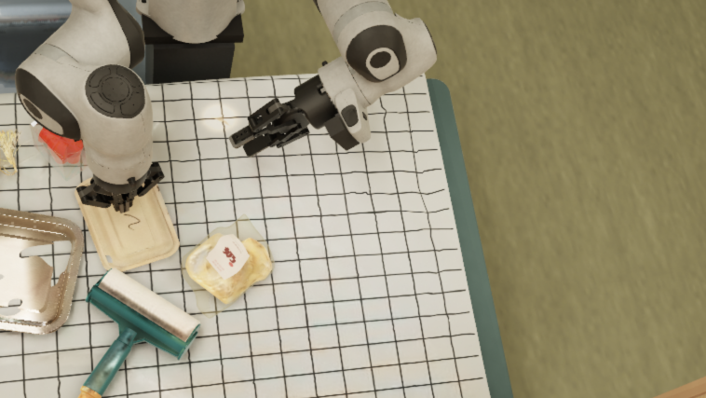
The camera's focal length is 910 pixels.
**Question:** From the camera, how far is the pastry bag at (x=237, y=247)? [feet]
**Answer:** 4.7 ft

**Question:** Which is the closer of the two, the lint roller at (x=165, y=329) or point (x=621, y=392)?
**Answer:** the lint roller at (x=165, y=329)

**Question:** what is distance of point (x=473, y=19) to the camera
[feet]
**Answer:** 8.9 ft

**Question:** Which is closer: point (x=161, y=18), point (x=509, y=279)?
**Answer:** point (x=161, y=18)

